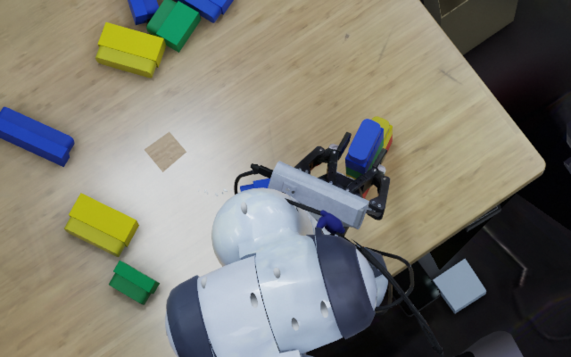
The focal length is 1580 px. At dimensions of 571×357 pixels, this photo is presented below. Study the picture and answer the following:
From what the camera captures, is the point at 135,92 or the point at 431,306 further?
the point at 431,306

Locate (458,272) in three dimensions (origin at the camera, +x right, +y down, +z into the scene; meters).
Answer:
(0.337, 0.184, 3.080)

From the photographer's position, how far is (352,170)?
2251 mm

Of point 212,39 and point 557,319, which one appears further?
point 557,319

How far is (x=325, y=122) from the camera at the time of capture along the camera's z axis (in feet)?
7.85

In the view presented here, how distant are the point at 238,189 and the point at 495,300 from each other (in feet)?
2.94

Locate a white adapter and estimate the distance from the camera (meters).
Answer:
(467,285), 3.072 meters

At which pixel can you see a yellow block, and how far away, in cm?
[145, 59], 240.4 cm

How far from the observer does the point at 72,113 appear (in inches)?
95.16

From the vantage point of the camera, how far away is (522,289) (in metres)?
3.09

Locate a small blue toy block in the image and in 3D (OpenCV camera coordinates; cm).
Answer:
(367, 140), at (11.4, -5.3, 220.0)

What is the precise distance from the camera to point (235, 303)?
1.57m

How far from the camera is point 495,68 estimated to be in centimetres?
322.7

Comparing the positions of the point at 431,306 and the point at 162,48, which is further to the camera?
the point at 431,306

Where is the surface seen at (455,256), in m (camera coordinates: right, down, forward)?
(0.336, 0.154, 3.120)

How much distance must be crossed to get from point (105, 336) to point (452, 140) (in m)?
0.59

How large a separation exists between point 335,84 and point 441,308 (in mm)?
824

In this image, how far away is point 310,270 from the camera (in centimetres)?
157.2

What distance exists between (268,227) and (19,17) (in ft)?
3.16

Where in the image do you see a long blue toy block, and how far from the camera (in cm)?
[45, 145], 236.9 cm

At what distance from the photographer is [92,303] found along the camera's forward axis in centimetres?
233.1
